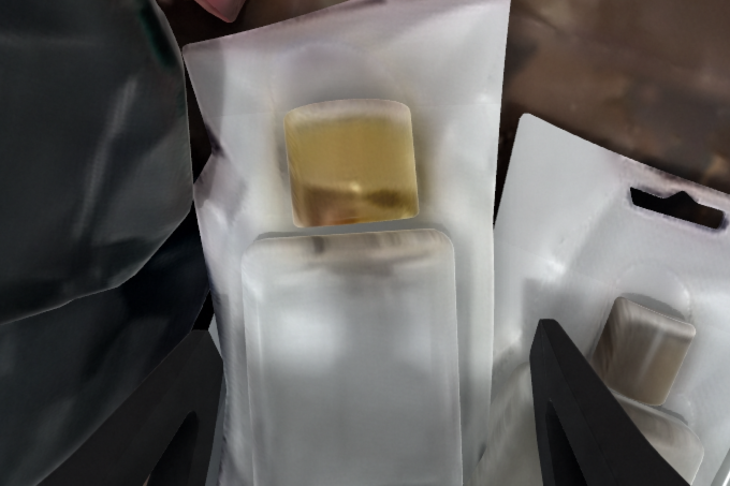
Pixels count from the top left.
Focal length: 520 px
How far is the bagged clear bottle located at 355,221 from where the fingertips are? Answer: 2.6cm
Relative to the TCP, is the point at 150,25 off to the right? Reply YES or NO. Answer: NO
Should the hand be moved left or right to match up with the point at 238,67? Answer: left
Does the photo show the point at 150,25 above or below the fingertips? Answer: above
